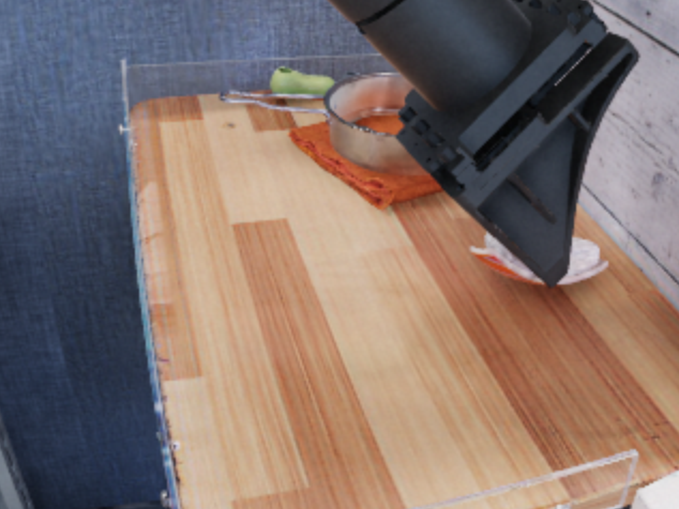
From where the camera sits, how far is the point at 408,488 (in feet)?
1.025

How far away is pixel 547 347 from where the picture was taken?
0.381 metres

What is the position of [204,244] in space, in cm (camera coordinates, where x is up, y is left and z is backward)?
(0.4, 7.1, -44.5)

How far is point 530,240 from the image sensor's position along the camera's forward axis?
0.379 m

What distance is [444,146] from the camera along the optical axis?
338mm

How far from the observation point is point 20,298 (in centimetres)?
73.5

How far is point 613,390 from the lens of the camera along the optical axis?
13.99 inches

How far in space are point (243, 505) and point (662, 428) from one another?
17.4 cm

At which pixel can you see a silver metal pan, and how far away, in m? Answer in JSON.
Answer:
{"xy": [375, 101], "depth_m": 0.559}

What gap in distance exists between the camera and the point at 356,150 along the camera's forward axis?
494mm

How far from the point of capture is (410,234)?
18.07 inches

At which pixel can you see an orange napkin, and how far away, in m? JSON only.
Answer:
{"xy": [322, 150], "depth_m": 0.515}

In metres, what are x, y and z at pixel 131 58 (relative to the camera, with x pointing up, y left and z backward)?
(0.149, 0.166, -0.641)
